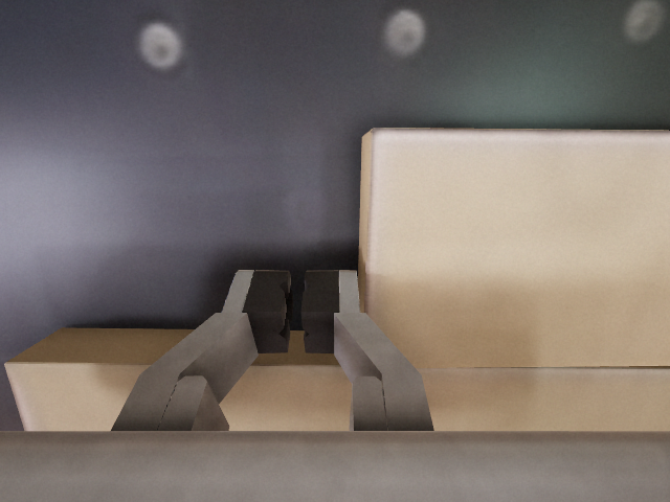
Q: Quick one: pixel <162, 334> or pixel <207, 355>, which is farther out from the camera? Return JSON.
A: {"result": "pixel <162, 334>"}
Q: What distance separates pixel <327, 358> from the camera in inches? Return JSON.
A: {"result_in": 3.9}
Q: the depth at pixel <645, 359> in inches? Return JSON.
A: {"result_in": 3.9}
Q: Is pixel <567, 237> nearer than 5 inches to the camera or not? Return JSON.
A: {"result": true}
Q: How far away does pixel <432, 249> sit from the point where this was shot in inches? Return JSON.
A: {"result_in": 3.4}
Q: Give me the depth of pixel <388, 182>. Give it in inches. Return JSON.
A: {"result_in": 3.2}
